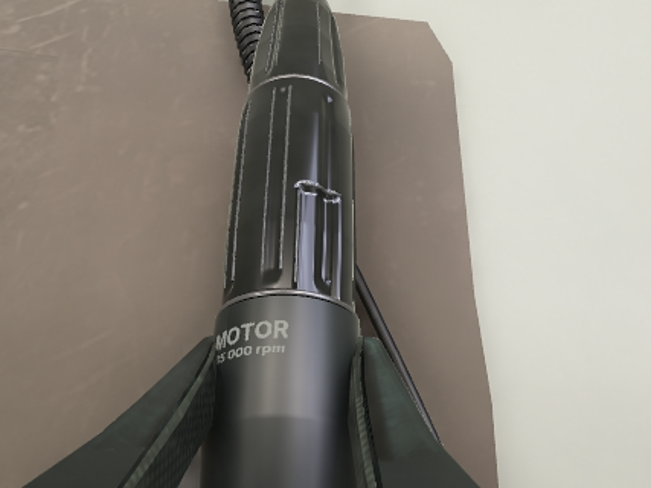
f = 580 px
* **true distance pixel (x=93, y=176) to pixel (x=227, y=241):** 6.5 centimeters
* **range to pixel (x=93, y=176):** 15.7 centimeters
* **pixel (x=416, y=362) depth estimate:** 13.2 centimeters
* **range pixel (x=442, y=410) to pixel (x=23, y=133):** 13.5 centimeters
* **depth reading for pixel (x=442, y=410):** 12.7 centimeters
